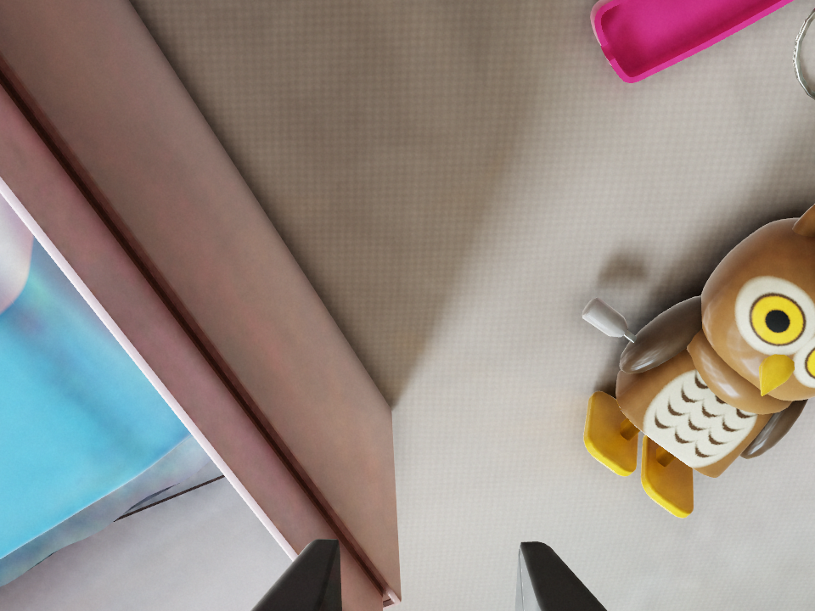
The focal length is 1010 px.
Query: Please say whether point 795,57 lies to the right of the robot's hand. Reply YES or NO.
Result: YES
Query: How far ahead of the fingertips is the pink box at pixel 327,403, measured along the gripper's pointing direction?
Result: 7.3 cm
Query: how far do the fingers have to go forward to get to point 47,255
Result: 7.8 cm
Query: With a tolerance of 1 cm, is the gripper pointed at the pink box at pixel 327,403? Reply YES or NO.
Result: NO
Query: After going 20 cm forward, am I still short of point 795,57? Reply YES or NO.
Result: NO
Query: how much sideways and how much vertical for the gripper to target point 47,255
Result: left: 6.9 cm, then up: 0.6 cm
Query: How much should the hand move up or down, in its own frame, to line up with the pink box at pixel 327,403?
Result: down: 2.2 cm
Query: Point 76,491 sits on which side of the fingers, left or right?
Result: left
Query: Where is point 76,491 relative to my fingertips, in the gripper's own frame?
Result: left: 6.4 cm, then down: 3.5 cm, then forward: 6.2 cm
